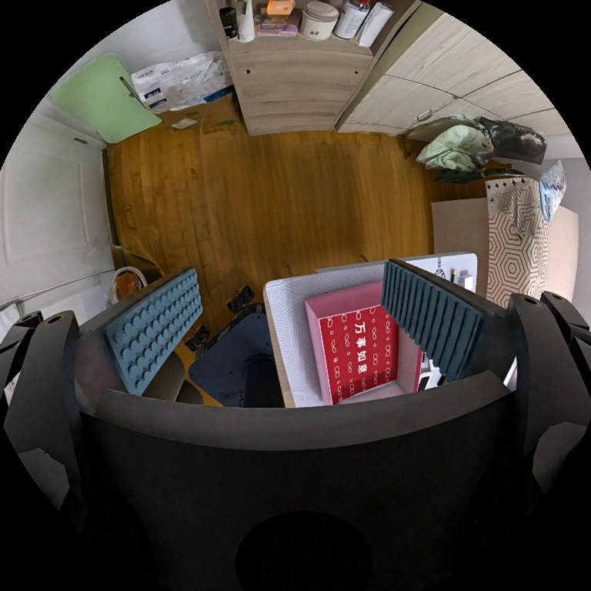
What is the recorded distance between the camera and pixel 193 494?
1.1 centimetres

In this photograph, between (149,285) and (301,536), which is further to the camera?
(149,285)

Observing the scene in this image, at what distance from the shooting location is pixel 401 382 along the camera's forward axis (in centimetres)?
47.7

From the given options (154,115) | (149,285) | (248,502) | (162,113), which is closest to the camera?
(248,502)

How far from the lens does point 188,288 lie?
8.6 cm

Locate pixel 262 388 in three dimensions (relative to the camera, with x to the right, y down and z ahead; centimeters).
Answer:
(-11.1, 31.9, 70.2)

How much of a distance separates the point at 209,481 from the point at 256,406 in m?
0.701

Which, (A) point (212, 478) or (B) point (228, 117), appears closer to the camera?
(A) point (212, 478)

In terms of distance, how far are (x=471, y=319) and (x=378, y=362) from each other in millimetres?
482

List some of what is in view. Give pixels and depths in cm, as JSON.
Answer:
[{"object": "pink box", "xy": [317, 307], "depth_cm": 36.6}]

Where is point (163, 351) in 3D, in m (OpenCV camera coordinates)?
(-0.043, 0.018, 0.061)

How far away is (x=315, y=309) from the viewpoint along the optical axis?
1.175 feet

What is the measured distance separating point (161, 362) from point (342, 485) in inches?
2.61

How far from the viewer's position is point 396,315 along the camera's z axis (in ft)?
0.277

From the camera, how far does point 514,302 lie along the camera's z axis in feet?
0.097

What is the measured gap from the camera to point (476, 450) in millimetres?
11

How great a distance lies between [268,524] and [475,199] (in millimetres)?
1266

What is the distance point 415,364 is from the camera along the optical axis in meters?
0.402
